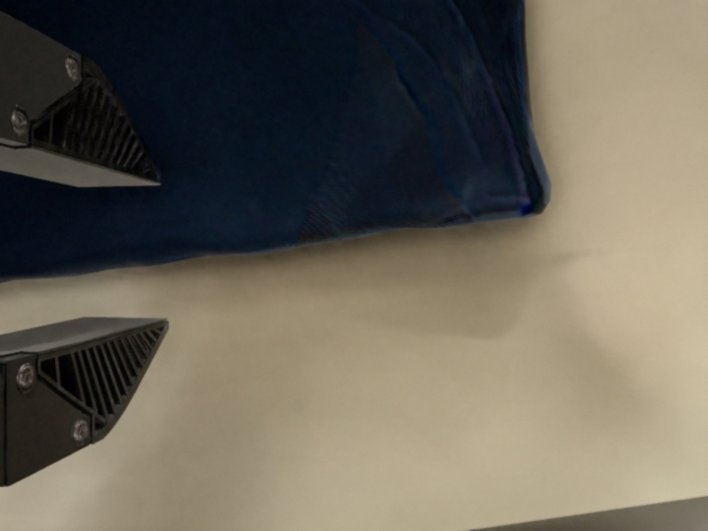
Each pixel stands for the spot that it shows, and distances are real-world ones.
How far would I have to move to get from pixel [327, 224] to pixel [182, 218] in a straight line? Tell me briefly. Close to 4.9 centimeters.
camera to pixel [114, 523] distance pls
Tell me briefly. Somewhere near 23.4 centimeters.
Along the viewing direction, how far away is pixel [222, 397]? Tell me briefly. Roughly 24.1 centimeters from the viewpoint.
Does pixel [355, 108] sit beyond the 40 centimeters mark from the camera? Nope
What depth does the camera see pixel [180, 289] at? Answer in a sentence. I'd say 24.5 centimeters.
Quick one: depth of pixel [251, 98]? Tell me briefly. Around 22.7 centimeters.
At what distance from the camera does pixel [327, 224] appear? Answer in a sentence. It's 22.4 centimeters away.
